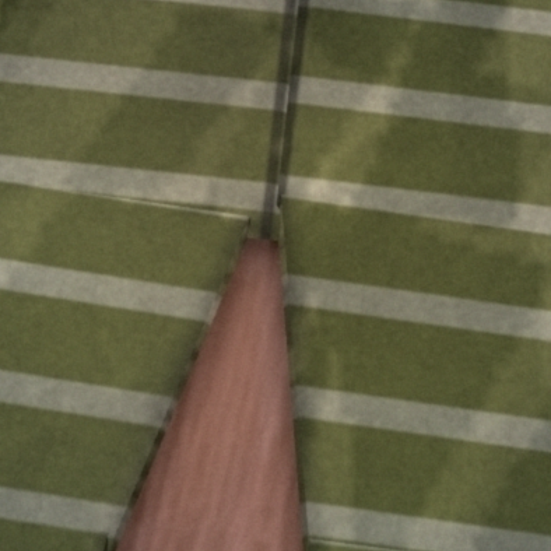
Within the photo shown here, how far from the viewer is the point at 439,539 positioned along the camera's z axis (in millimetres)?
482

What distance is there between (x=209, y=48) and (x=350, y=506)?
0.380 feet

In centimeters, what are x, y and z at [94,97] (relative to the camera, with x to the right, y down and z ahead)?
(-4.1, -4.1, 52.3)

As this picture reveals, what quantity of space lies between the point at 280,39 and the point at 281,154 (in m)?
0.030

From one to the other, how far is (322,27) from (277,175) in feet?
0.133

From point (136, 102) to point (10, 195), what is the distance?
37 millimetres

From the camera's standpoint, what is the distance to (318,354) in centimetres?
49.9

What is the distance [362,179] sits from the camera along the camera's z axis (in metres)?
0.518

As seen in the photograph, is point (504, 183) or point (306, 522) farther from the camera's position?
point (504, 183)

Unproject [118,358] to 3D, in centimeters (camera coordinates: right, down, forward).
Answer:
(-3.4, 1.8, 49.6)

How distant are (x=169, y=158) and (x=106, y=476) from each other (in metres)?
0.077

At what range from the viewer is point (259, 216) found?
513 millimetres

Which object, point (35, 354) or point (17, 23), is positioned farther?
point (17, 23)

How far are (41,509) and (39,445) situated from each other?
0.014 m

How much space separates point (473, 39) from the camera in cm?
53.5

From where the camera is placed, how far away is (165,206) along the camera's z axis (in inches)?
20.17

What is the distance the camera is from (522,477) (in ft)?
1.603

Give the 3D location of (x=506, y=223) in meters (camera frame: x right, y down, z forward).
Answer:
(0.052, -0.012, 0.515)

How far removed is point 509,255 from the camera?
1.678 ft

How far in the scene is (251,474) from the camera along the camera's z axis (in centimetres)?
49.1

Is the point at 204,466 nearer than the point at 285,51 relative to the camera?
Yes
